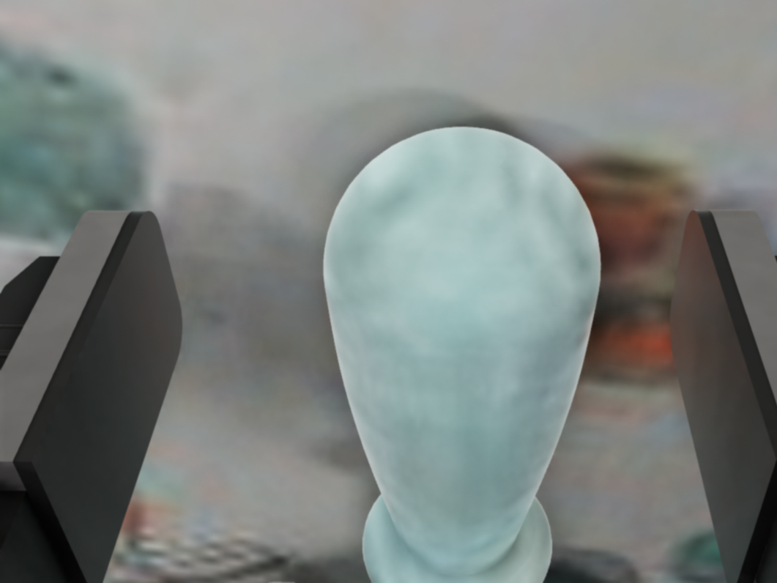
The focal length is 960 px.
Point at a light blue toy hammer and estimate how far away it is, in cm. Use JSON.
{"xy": [428, 252], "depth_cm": 9.3}
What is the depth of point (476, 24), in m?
0.107
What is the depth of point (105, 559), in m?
0.096
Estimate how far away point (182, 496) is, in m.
0.161
